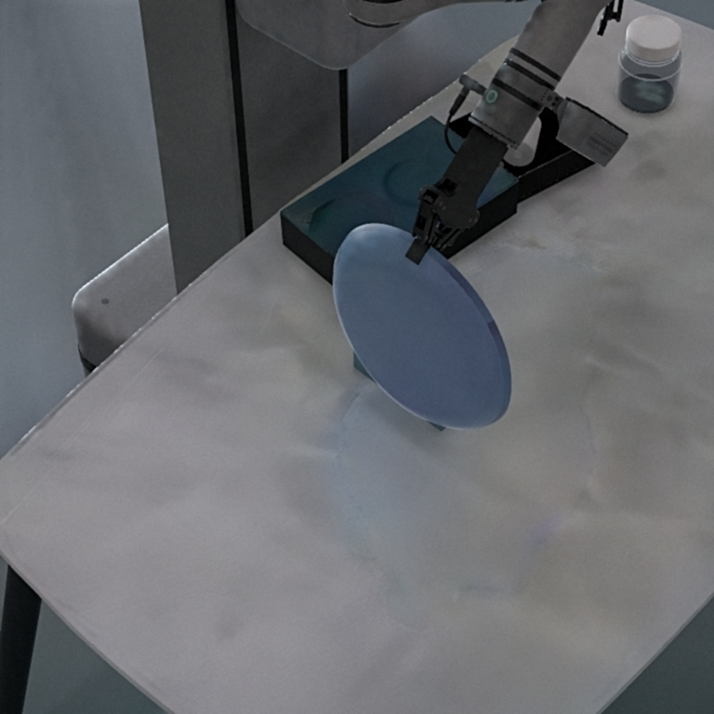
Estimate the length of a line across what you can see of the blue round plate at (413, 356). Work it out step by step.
Real span ≈ 24.4 cm
Opposite edges: (351, 232), (489, 425)
Span in the image = √((489 − 351)² + (425 − 232)²) = 237 px
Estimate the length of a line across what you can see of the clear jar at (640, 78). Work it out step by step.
Real span ≈ 7.7 cm
Opposite edges: (617, 76), (678, 83)
Span in the image = √((678 − 617)² + (83 − 76)²) = 61 px
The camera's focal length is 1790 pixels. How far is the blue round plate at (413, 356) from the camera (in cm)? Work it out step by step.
Distance = focal length × real span / span in the image = 1790 × 24.4 / 237 = 184.3 cm
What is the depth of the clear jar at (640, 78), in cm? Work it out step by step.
Distance = focal length × real span / span in the image = 1790 × 7.7 / 61 = 226.0 cm
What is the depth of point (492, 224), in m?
2.15
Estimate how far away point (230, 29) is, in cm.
215.9
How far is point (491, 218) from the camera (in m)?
2.13
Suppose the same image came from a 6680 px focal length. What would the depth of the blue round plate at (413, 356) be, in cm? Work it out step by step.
Distance = focal length × real span / span in the image = 6680 × 24.4 / 237 = 687.7 cm
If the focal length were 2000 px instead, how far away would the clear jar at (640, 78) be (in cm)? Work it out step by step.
Distance = focal length × real span / span in the image = 2000 × 7.7 / 61 = 252.5 cm
